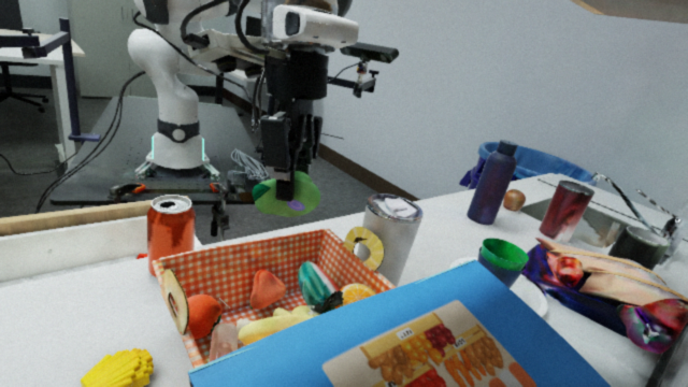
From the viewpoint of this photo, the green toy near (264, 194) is 46.5cm away.
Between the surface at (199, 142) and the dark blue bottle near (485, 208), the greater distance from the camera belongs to the surface at (199, 142).
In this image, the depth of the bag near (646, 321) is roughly 61.2cm.
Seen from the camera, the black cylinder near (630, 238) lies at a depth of 84.2cm.
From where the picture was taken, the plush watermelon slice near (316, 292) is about 52.9cm away.
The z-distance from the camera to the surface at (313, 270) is 55.3cm.
